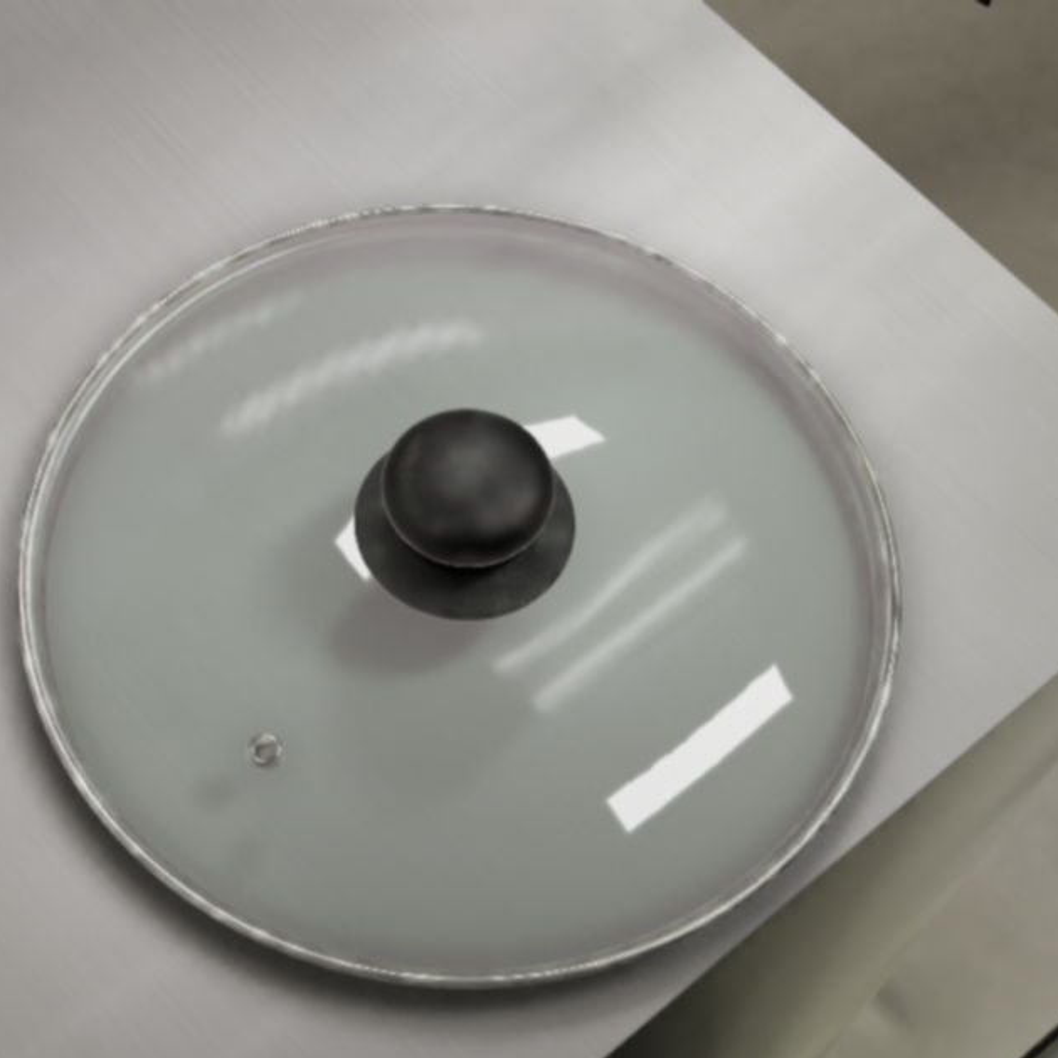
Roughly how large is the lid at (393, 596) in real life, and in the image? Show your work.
Real span ≈ 24.6 cm
Opposite edges: (15, 596), (901, 596)
Span in the image = 901 − 15 = 886 px
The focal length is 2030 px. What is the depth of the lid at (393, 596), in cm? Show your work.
Distance = focal length × real span ÷ span in the image = 2030 × 24.6 ÷ 886 = 56.4 cm
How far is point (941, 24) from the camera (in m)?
1.91
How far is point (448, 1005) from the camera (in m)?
0.52
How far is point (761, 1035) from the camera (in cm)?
77.9
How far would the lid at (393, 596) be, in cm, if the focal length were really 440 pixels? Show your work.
Distance = focal length × real span ÷ span in the image = 440 × 24.6 ÷ 886 = 12.2 cm
